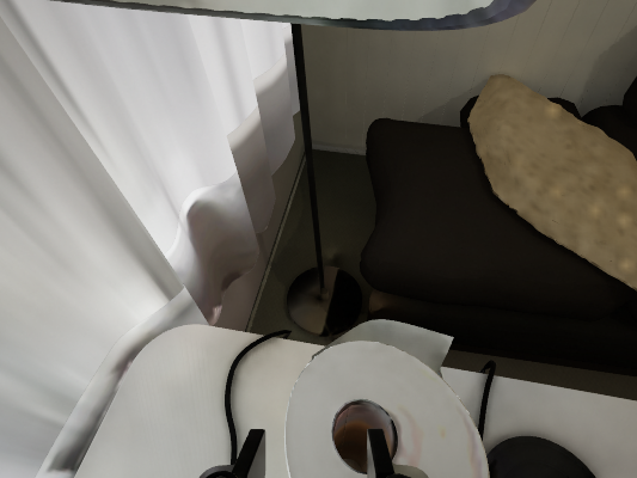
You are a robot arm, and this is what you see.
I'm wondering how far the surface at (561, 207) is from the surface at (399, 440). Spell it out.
one thousand eight millimetres
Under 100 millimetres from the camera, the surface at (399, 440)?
no
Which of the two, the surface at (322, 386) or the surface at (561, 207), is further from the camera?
the surface at (561, 207)
